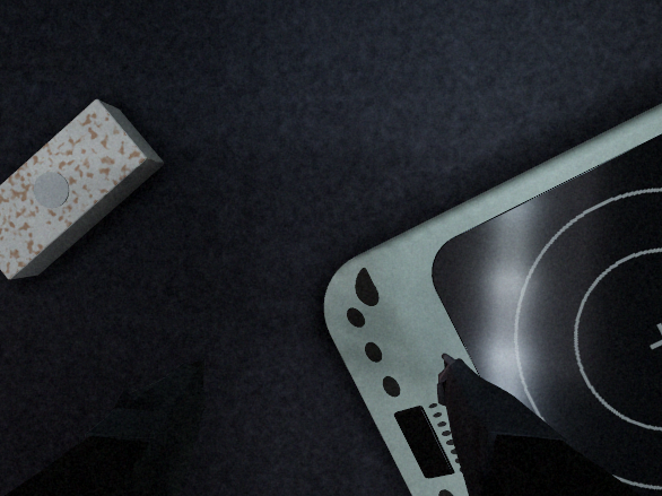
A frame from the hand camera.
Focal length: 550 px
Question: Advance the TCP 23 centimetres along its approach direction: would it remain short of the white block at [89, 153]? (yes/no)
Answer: no

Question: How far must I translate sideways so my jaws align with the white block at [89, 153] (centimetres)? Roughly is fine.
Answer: left: 9 centimetres

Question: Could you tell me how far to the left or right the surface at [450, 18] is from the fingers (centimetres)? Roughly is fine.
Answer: right: 5 centimetres

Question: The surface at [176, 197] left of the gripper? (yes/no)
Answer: yes

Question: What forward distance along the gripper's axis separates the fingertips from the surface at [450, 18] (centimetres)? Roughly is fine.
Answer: ~14 centimetres

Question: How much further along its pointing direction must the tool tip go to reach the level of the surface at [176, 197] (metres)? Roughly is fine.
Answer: ~0.11 metres

